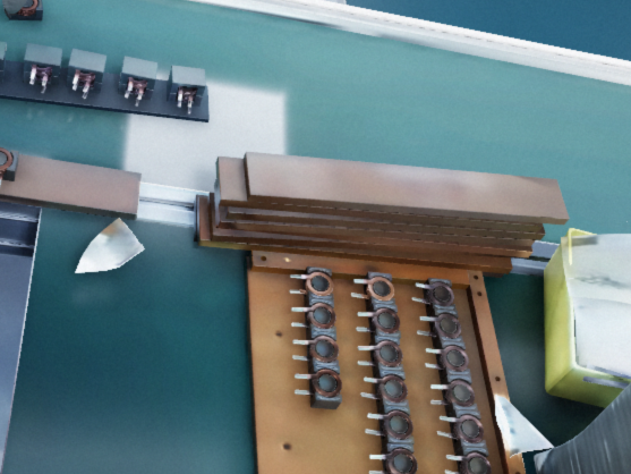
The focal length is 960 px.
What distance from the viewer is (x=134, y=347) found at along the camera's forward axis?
0.789m

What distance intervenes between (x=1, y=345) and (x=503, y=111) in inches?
36.19

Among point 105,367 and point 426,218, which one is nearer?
point 105,367

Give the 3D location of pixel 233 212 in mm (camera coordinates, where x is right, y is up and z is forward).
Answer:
(-69, 21, 816)

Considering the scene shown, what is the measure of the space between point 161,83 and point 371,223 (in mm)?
265

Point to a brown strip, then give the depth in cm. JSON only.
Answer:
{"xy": [117, 184], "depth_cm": 86.2}

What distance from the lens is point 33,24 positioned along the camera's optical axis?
3.142ft

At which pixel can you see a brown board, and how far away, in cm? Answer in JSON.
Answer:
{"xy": [331, 187], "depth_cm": 83.4}

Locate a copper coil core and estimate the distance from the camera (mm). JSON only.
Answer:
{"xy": [383, 346], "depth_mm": 831}

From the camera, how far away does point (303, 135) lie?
978 millimetres

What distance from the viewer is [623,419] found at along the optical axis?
2.381ft

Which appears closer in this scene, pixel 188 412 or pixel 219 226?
pixel 188 412

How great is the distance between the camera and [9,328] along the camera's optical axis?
1.578 metres

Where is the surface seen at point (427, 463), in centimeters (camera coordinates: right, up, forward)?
(9.2, -18.6, 79.4)

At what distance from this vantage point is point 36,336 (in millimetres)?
769

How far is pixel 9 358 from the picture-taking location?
5.079 ft

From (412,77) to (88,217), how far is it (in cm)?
41.6

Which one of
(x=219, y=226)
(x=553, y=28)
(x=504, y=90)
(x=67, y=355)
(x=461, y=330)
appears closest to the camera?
(x=67, y=355)

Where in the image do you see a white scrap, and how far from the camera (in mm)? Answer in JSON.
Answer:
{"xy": [119, 239], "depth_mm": 816}

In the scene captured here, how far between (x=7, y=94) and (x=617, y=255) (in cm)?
59.1

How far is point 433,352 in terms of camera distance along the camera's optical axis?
840 millimetres
